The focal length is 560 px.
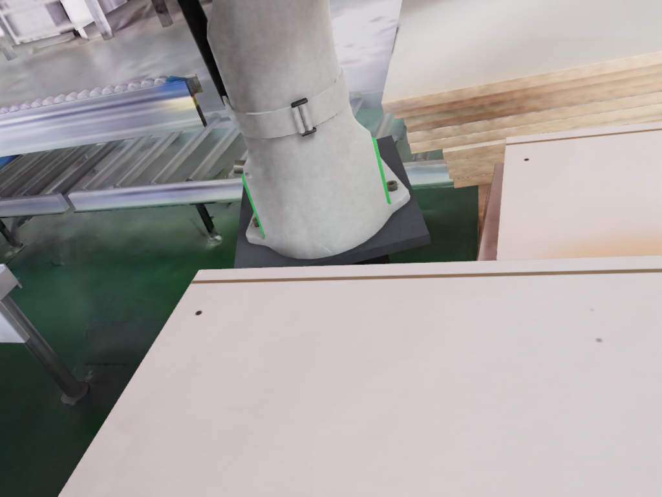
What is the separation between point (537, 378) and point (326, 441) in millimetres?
140

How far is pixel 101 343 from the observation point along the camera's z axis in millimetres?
2126

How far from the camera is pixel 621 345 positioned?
0.367 m

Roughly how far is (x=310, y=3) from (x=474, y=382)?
31.3cm

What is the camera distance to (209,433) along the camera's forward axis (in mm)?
375

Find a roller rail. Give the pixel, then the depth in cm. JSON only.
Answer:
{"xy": [175, 114], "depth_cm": 134.3}

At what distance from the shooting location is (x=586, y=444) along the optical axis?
316 millimetres

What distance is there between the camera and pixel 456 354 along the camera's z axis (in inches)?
15.34

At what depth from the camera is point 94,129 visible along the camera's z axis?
143.7 cm

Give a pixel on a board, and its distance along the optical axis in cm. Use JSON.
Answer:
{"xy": [498, 160], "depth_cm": 93.8}

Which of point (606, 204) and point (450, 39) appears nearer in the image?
point (606, 204)

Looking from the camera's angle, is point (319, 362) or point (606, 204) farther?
point (606, 204)

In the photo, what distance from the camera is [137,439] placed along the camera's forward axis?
1.258ft

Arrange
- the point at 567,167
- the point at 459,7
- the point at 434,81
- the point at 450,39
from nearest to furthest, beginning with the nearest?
1. the point at 567,167
2. the point at 434,81
3. the point at 450,39
4. the point at 459,7

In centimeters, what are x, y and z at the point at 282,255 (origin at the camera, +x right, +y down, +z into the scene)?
(-5.1, 0.7, 59.4)

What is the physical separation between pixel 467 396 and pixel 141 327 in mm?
1966

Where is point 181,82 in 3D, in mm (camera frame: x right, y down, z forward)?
(-341, -379, 1283)

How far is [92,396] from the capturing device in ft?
6.259

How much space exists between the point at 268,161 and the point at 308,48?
0.368 ft
